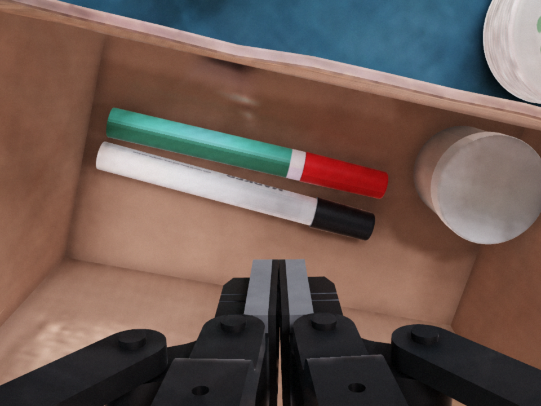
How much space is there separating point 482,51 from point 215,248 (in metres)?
0.18

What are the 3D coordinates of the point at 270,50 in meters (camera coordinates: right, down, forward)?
(0.000, -0.038, 0.149)

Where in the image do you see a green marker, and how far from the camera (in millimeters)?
(261, 154), 298 millimeters

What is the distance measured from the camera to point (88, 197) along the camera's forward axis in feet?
1.04

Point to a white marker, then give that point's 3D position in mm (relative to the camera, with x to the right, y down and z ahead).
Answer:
[221, 184], at (-25, -9, 301)

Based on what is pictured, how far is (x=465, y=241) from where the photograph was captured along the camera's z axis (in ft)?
1.07

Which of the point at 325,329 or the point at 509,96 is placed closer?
the point at 325,329

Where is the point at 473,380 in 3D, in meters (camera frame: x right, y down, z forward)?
(0.032, 0.028, 0.094)

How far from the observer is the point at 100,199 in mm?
318

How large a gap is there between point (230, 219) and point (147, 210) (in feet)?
0.14

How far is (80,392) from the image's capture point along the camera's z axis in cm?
9.4

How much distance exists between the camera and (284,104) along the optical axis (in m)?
0.31

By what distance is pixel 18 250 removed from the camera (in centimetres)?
24.8

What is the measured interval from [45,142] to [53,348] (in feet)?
0.27

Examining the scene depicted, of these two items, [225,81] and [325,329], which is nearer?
[325,329]

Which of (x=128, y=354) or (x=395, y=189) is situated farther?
(x=395, y=189)

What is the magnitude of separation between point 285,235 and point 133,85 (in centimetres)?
11.1

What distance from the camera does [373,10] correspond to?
0.30 m

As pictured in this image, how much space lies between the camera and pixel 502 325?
0.28 meters
